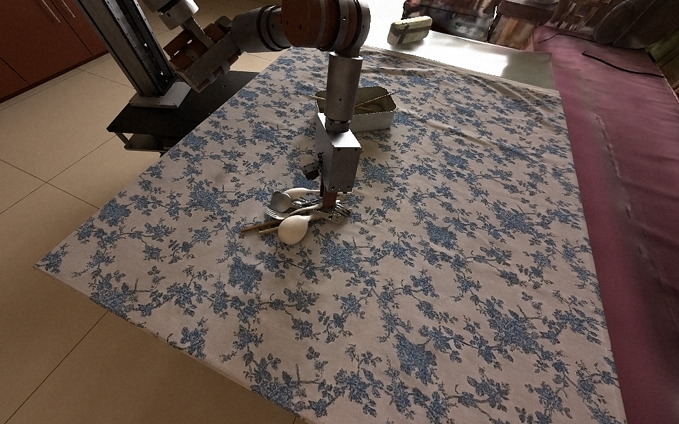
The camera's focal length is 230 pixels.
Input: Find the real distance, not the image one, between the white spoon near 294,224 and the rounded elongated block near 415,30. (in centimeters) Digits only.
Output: 99.3
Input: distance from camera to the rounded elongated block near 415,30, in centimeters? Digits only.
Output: 94.8
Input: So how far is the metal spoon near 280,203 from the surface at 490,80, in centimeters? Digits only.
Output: 88.0
